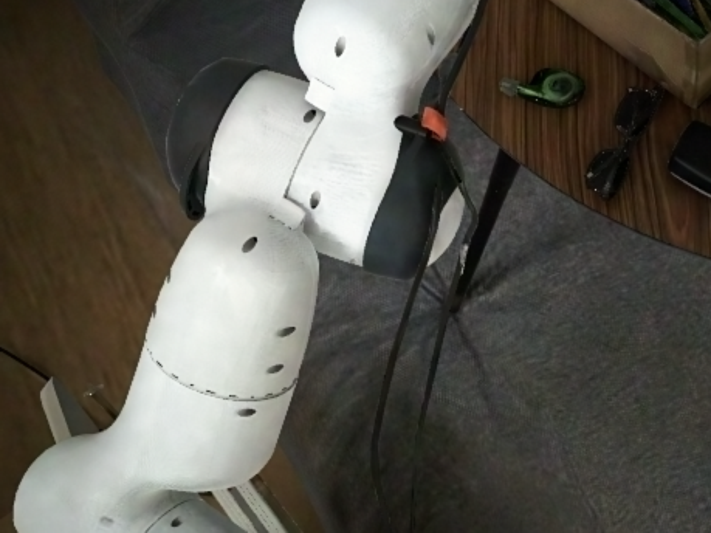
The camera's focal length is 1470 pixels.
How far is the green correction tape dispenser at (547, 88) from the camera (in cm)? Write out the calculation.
Actual size ≈ 8.6 cm
Edge pixels: (500, 88), (585, 88)
Size in pixels = 585 - 500 = 85 px
Depth = focal length · actual size / size in pixels = 1470 · 8.6 / 85 = 148.7 cm
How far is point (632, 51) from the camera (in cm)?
149.0
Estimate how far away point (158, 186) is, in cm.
259.4
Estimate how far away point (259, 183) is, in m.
1.010
